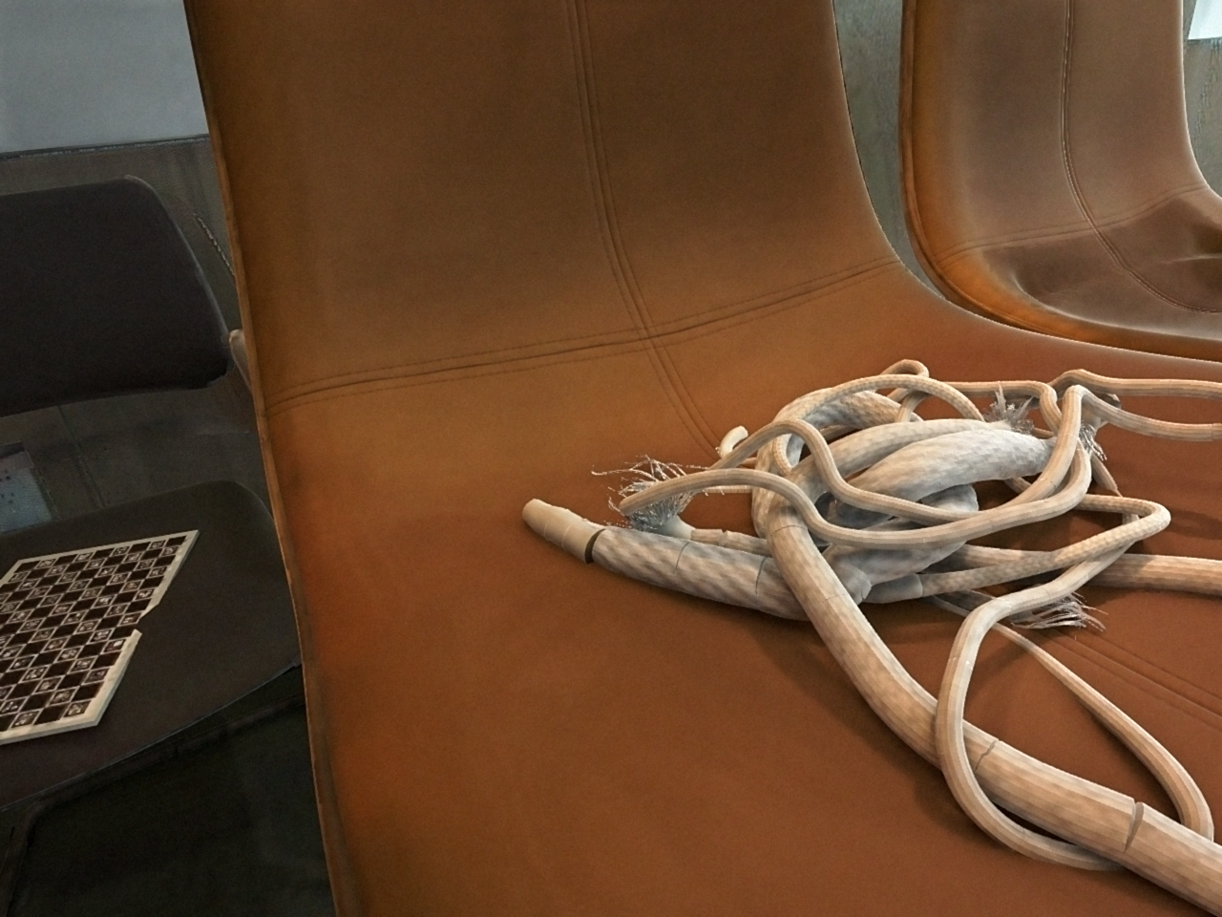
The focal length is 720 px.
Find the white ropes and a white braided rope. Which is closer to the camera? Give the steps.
White ropes: pixel (601, 548), depth ≈ 27.1 cm
White braided rope: pixel (1012, 772), depth ≈ 16.5 cm
Compare the depths: 16.5 < 27.1
Closer to the camera: white braided rope
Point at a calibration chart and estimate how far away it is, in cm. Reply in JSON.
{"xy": [69, 645], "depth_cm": 67.7}
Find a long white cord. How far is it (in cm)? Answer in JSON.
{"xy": [1065, 451], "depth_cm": 24.4}
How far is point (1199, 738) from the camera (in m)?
0.191
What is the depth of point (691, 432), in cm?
39.2
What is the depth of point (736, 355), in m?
0.427
